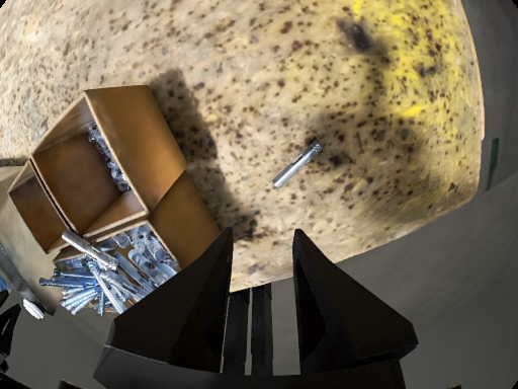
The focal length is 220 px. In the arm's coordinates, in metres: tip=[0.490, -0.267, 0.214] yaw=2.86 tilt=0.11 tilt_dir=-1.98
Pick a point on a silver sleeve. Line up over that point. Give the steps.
Silver sleeve: pixel (291, 168)
Spot straight below the gripper: (261, 151)
Offset right in the image ≈ 0.035 m
Offset up in the image ≈ -0.015 m
Image right, in the arm's axes = (cos(yaw), sin(yaw)) = (cos(2.86), sin(2.86)) = (-0.961, 0.278)
Image up, in the arm's axes = (-sin(yaw), cos(yaw)) = (-0.278, -0.961)
Move = offset right × image right + offset up × image up = 0.035 × (-0.961, 0.278) + (-0.015) × (-0.278, -0.961) = (-0.029, 0.024) m
Goal = tip + move = (0.490, -0.267) + (-0.029, 0.024) = (0.461, -0.243) m
Distance to move = √((-0.029)² + 0.024²) = 0.038 m
Lined up already (within 0.02 m)? 0.038 ≥ 0.02, so no
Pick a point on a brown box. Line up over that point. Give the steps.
Brown box: pixel (52, 224)
Spot straight below the gripper: (261, 151)
Offset right in the image ≈ -0.310 m
Offset up in the image ≈ -0.076 m
Image right, in the arm's axes = (cos(yaw), sin(yaw)) = (cos(2.86), sin(2.86)) = (-0.961, 0.278)
Image up, in the arm's axes = (-sin(yaw), cos(yaw)) = (-0.278, -0.961)
Move = offset right × image right + offset up × image up = -0.310 × (-0.961, 0.278) + (-0.076) × (-0.278, -0.961) = (0.319, -0.013) m
Goal = tip + move = (0.490, -0.267) + (0.319, -0.013) = (0.809, -0.280) m
Distance to move = √(0.319² + (-0.013)²) = 0.319 m
Lined up already (within 0.02 m)? 0.319 ≥ 0.02, so no
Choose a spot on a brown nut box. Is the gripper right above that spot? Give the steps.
Brown nut box: pixel (87, 179)
Spot straight below the gripper: (261, 151)
Offset right in the image ≈ -0.208 m
Offset up in the image ≈ -0.011 m
Image right, in the arm's axes = (cos(yaw), sin(yaw)) = (cos(2.86), sin(2.86)) = (-0.961, 0.278)
Image up, in the arm's axes = (-sin(yaw), cos(yaw)) = (-0.278, -0.961)
Move = offset right × image right + offset up × image up = -0.208 × (-0.961, 0.278) + (-0.011) × (-0.278, -0.961) = (0.203, -0.047) m
Goal = tip + move = (0.490, -0.267) + (0.203, -0.047) = (0.693, -0.314) m
Distance to move = √(0.203² + (-0.047)²) = 0.208 m
Lined up (within 0.02 m)? 0.208 ≥ 0.02, so no
